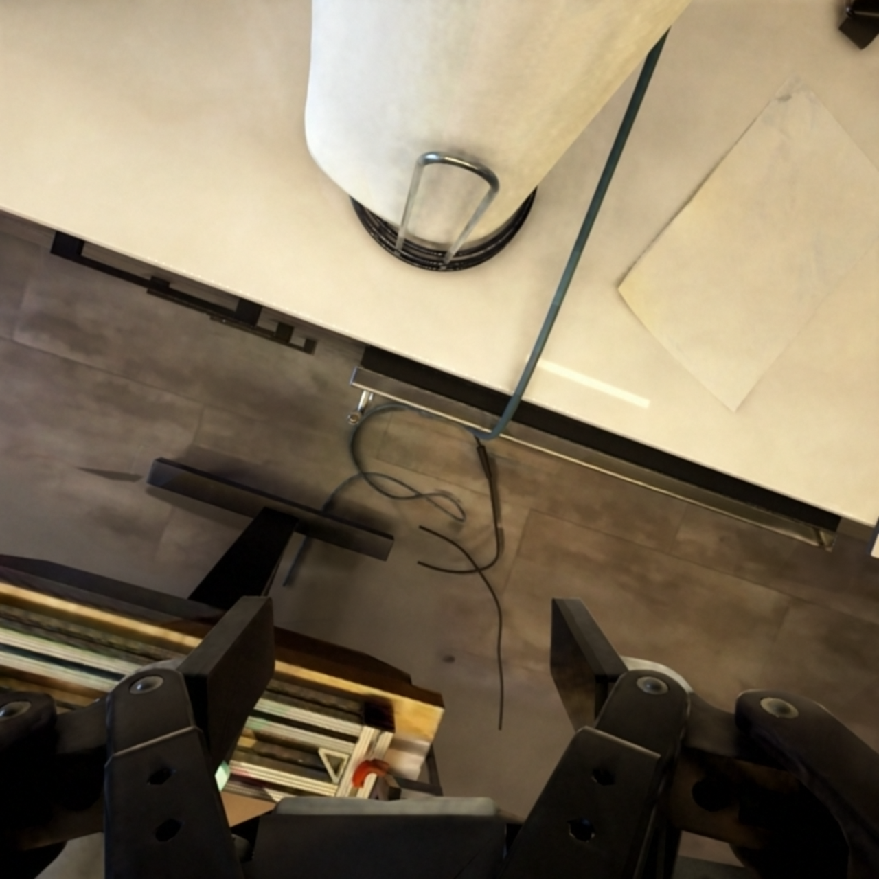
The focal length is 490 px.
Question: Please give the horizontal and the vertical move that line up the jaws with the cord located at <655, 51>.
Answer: 15.7 centimetres right and 29.7 centimetres up in the tool frame.

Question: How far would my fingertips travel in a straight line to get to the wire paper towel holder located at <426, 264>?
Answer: approx 34.9 centimetres

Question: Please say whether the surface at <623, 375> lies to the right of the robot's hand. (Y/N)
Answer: Y

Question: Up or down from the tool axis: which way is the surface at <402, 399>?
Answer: For pointing at the surface at <402, 399>, the required vertical shift in the gripper frame is up.

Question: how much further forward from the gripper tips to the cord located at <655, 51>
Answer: Roughly 23.4 centimetres.

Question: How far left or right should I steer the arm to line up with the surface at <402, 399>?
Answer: From here, 3.2 centimetres left.

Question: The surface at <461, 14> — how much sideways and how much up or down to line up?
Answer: Correction is 1.4 centimetres right and 18.9 centimetres up.

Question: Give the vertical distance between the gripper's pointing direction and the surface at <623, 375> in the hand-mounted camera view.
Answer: That's 7.6 centimetres up, gripper frame.

